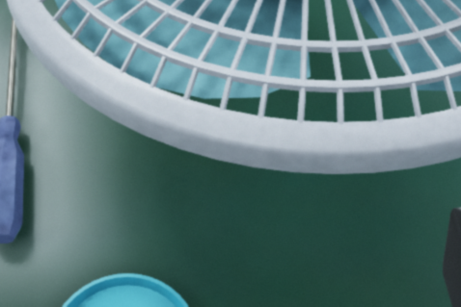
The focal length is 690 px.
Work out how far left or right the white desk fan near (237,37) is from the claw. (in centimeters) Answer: 1.4 centimetres right
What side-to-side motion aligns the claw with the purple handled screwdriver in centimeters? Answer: 8.0 centimetres left
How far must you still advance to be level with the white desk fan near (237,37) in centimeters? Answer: 8.2 centimetres
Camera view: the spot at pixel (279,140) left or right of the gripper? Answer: Right
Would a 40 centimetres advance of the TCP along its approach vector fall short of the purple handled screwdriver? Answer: No
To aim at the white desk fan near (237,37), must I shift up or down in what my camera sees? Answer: Up
